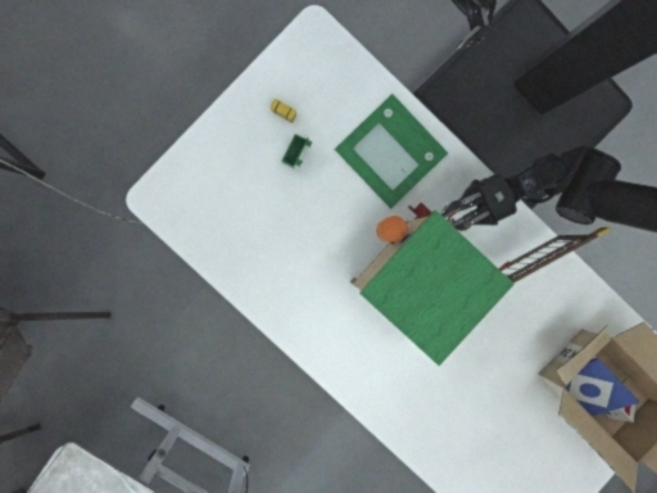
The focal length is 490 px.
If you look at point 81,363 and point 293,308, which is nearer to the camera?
point 293,308

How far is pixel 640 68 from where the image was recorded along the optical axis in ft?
6.330

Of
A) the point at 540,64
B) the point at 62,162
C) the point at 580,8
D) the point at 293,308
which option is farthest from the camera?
the point at 580,8

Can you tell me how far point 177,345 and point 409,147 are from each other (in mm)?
1195

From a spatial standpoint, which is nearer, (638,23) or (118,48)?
(638,23)

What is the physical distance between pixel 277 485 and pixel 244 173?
1313 mm

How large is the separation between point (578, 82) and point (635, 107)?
73.6 centimetres

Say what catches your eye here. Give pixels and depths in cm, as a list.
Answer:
- bale [289,113]: 99.8 cm
- hutch [433,265]: 83.6 cm
- chair [16,352]: 134.2 cm
- orange cylinder [390,229]: 86.6 cm
- green open container [299,148]: 103.3 cm
- panel [386,164]: 104.4 cm

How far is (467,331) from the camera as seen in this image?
842mm

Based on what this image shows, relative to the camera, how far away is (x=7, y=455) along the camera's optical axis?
175.1 cm

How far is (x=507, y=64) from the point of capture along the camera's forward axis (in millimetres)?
1647

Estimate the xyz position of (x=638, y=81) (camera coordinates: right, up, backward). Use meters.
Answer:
(1.225, 0.652, -1.929)

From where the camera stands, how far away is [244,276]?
1030mm

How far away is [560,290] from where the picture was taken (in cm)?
107.4

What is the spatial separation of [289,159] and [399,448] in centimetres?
66.3

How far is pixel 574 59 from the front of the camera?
4.389ft

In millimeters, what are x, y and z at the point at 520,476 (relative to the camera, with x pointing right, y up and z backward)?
(420, -505, -1070)

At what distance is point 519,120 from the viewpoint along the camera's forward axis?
5.412ft
